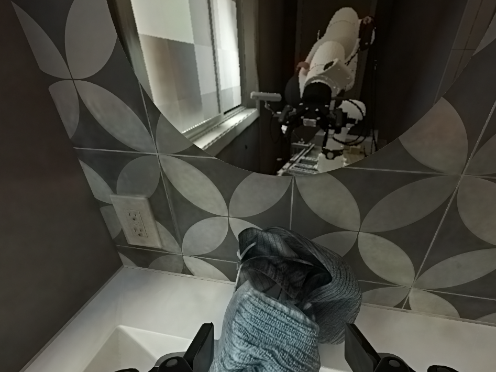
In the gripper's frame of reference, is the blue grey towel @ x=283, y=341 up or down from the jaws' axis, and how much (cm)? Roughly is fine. down by 5 centimetres
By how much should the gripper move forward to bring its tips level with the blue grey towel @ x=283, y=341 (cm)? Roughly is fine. 7 centimetres
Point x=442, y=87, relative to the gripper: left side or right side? right
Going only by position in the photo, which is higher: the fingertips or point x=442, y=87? point x=442, y=87
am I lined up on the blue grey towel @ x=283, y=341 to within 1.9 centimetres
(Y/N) N
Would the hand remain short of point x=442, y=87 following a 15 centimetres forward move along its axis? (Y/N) N
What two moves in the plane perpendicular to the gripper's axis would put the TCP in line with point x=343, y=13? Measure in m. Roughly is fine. right by 0.07 metres, up by 0.28 metres
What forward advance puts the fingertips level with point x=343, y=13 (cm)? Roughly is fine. 4 centimetres
